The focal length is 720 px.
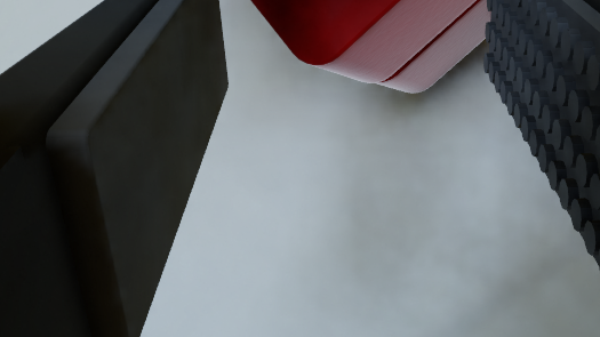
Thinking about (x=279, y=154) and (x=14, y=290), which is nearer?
(x=14, y=290)

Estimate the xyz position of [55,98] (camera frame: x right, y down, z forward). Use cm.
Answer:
(-1.9, -0.5, 5.5)

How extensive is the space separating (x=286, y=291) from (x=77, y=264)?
164mm

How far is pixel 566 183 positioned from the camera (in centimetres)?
7.2

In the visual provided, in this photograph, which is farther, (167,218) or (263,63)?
(263,63)

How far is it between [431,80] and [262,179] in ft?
0.200

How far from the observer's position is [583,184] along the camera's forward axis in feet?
0.218

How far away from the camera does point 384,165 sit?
0.668ft

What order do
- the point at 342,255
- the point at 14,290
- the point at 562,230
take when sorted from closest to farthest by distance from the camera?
the point at 14,290
the point at 562,230
the point at 342,255

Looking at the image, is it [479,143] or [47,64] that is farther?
[479,143]

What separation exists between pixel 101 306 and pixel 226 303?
170 millimetres

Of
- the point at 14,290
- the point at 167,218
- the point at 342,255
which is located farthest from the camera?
the point at 342,255

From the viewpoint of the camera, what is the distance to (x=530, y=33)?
85 millimetres

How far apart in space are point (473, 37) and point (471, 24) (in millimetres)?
12

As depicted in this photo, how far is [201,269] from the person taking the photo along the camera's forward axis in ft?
0.745

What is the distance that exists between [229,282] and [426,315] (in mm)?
62

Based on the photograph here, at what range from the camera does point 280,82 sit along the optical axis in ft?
0.706

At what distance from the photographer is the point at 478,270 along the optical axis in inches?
7.65

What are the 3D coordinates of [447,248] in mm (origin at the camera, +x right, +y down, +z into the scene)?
(40, 22, 197)

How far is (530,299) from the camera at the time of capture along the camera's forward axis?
189mm

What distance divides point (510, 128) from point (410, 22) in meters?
0.065

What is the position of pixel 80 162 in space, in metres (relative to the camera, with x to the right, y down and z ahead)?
(-0.016, 0.000, 0.051)

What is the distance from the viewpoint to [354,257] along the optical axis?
208 millimetres
